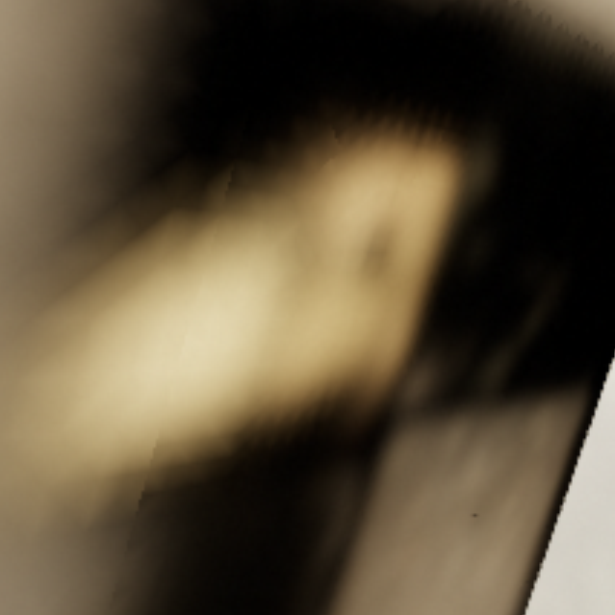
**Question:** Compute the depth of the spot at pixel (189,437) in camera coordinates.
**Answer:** 4.9 feet.

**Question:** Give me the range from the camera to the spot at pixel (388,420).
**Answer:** 6.5 feet.

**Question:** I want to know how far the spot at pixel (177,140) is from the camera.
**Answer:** 4.1 feet.

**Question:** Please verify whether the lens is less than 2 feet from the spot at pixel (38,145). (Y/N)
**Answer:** N.

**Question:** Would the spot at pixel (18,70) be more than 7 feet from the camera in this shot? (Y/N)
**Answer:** N.

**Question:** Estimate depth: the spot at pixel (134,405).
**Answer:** 4.5 feet.

